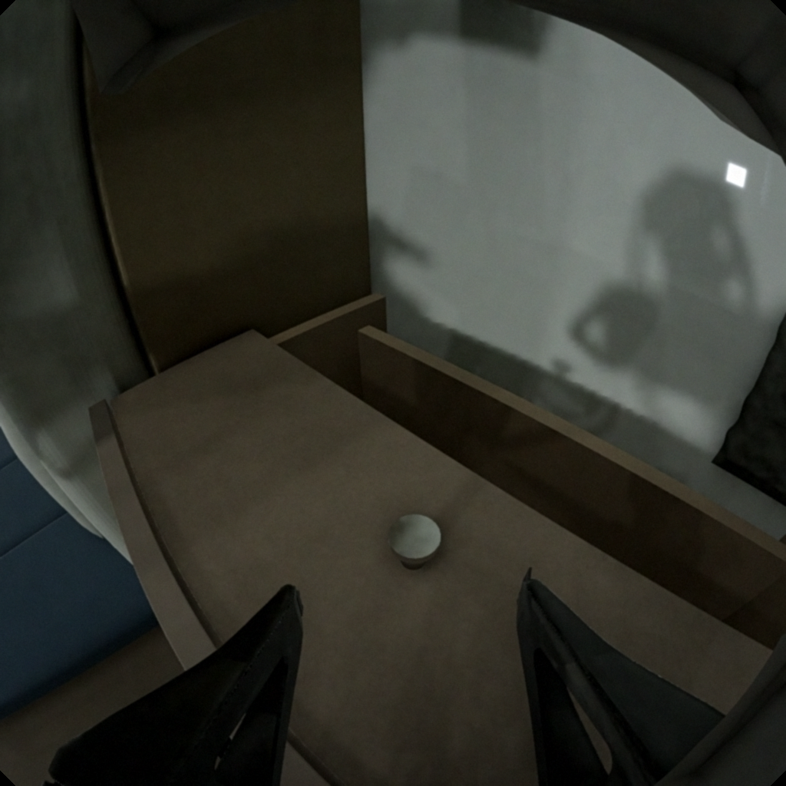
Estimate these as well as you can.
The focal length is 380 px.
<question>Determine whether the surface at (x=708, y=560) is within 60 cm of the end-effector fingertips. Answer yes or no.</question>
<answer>yes</answer>
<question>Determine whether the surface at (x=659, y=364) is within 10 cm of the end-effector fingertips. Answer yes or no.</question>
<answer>no</answer>
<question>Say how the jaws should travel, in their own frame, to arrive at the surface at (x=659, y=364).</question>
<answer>right by 20.1 cm, then up by 1.8 cm, then forward by 17.9 cm</answer>
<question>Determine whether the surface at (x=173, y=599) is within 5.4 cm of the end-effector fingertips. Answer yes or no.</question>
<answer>no</answer>
